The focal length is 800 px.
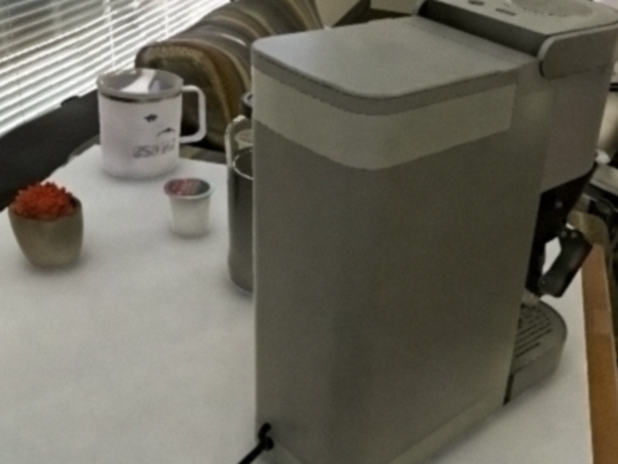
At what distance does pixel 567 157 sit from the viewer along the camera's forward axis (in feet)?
1.769

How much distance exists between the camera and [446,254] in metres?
0.488

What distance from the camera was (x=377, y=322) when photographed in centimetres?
46.9

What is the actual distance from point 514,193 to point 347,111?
158 mm

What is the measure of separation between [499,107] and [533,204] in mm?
98

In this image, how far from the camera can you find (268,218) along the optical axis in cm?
48.9

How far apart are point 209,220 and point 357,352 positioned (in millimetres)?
426

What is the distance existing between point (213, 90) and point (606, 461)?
76.8 centimetres

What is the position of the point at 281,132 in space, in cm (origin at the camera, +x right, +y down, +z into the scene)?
(-1.4, -5.4, 45.4)

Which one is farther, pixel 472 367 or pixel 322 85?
pixel 472 367

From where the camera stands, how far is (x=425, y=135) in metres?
0.431

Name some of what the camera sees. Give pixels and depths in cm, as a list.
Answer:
- gray coffee maker (393,110): 40.6 cm
- white container (139,147): 95.7 cm

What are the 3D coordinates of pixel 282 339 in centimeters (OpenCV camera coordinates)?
(-1.5, 6.8, 51.6)

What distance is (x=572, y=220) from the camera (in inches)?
41.18

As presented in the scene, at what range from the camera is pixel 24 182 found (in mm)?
1408

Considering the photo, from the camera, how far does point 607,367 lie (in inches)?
29.53

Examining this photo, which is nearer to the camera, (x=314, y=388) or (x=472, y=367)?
(x=314, y=388)
